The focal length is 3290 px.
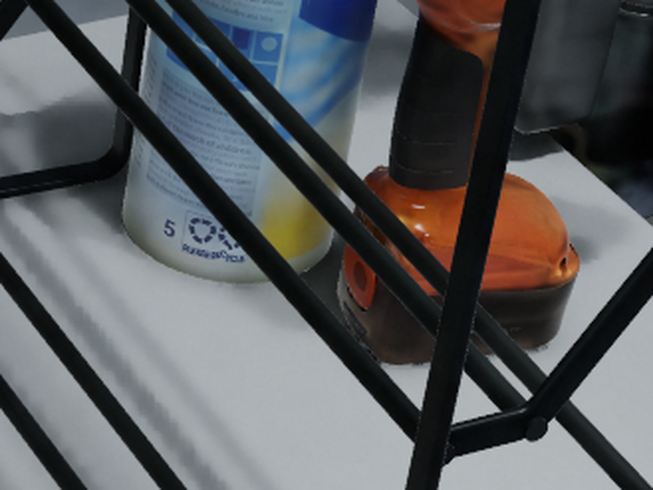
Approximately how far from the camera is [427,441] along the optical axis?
1126 mm

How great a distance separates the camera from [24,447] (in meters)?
1.498

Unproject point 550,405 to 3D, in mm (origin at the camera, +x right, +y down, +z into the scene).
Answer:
(79, 57, 1156)

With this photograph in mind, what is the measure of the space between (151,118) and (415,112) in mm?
279

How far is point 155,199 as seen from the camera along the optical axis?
1621 millimetres

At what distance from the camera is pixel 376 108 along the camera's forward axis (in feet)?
5.862

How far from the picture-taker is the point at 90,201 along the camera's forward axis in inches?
65.82

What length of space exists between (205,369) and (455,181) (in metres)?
0.149

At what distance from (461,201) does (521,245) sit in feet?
0.118

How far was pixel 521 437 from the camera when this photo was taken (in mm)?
1157

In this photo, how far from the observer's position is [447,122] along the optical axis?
154.0 centimetres

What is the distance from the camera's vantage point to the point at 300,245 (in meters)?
1.632

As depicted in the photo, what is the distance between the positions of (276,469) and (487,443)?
1.222 ft

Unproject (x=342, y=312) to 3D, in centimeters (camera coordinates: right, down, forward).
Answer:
(0.8, 3.3, 162.3)

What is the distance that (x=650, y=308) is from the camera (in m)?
1.665

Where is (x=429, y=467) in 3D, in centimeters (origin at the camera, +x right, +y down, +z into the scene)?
(3.5, 7.6, 112.8)

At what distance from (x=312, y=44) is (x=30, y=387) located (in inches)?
8.25
